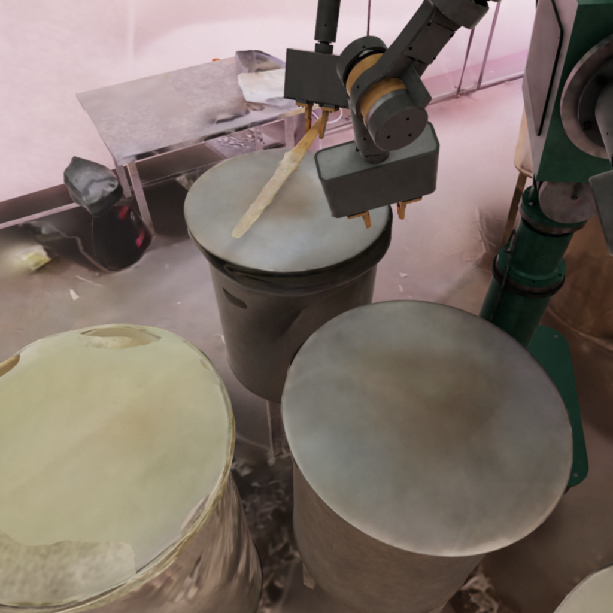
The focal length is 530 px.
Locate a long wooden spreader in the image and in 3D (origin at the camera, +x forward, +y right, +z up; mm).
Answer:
(257, 209), at (923, -86, 169)

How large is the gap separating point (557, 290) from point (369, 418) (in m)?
0.582

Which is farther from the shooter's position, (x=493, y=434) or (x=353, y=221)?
(x=353, y=221)

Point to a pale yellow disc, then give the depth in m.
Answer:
[76, 410], 0.737 m

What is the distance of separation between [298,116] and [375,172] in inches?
78.18

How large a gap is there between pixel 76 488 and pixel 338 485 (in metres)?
0.329

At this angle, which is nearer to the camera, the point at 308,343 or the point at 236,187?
the point at 308,343

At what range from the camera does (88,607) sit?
593mm

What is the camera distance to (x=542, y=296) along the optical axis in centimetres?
106.1

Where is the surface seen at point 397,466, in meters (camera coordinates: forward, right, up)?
(0.674, 0.117, -0.204)

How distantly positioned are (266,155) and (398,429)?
70.6 cm

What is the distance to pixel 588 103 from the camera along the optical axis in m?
0.644

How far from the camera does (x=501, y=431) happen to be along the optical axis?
709mm

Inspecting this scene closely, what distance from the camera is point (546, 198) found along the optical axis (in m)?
0.895

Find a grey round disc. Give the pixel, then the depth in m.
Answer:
[421, 378], 0.759 m

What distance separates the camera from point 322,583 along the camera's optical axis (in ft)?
3.290

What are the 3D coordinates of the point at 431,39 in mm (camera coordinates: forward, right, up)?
(435, 104, 220)

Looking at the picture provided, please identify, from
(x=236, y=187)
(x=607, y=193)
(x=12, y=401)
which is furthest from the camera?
(x=236, y=187)

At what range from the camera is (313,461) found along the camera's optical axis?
68.2cm

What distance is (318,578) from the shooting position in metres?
1.003
